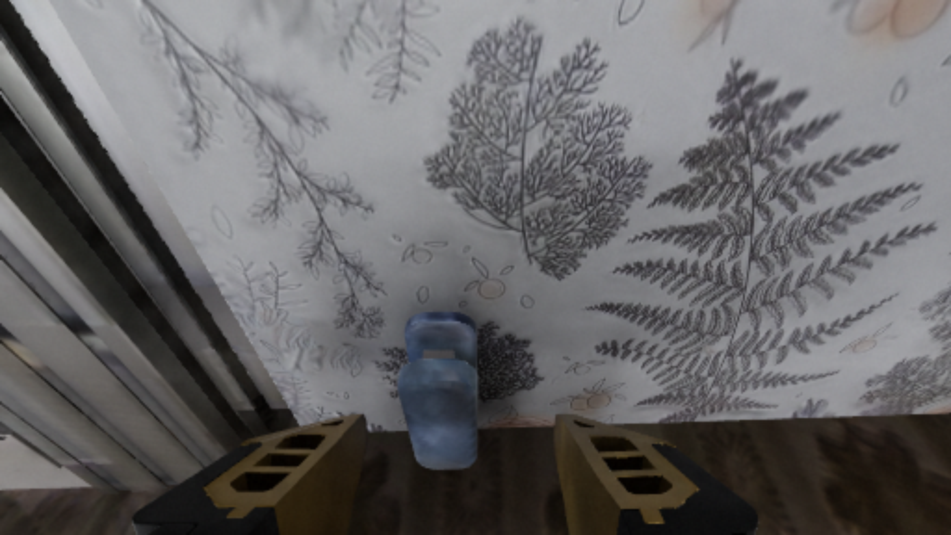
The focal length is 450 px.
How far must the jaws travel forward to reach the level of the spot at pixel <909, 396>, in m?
About 0.039 m

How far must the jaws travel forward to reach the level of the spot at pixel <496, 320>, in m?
About 0.020 m

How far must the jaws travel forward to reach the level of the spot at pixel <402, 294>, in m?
About 0.015 m

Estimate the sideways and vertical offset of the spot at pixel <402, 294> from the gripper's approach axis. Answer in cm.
Left by 1.9 cm and up by 4.3 cm

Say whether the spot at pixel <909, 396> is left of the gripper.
No

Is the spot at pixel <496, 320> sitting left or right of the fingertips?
Right

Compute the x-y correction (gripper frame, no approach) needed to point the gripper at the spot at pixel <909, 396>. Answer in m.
Right by 0.189 m and down by 0.015 m

